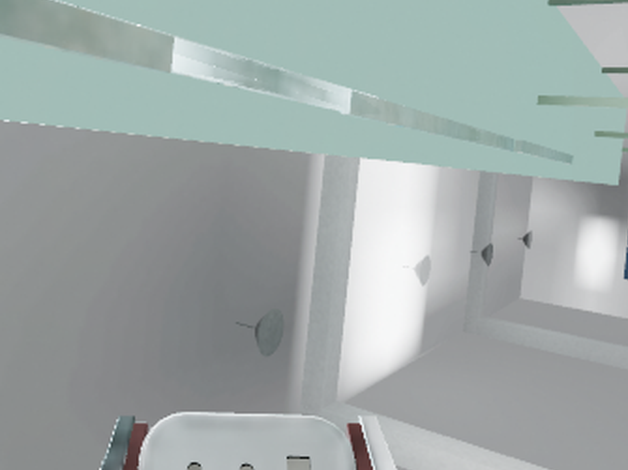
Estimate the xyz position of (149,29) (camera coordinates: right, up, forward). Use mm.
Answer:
(-210, 262, 795)

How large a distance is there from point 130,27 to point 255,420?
72.3 centimetres

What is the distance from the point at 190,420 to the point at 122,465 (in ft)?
0.05

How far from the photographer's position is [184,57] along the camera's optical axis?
88.2 centimetres

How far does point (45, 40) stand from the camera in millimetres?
661

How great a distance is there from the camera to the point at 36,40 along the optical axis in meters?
0.65

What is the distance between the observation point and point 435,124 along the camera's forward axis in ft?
5.90

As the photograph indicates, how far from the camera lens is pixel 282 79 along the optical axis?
1.11 m

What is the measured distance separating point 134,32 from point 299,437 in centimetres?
73.0

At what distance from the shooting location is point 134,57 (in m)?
0.78

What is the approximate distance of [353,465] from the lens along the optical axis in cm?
13.7

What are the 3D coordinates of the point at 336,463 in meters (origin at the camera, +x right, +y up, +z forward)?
(0.004, -0.044, 0.136)

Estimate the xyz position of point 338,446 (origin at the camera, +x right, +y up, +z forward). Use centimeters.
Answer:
(0.4, -4.2, 13.8)

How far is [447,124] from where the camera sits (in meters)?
1.88

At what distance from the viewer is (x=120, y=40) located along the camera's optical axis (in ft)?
2.48
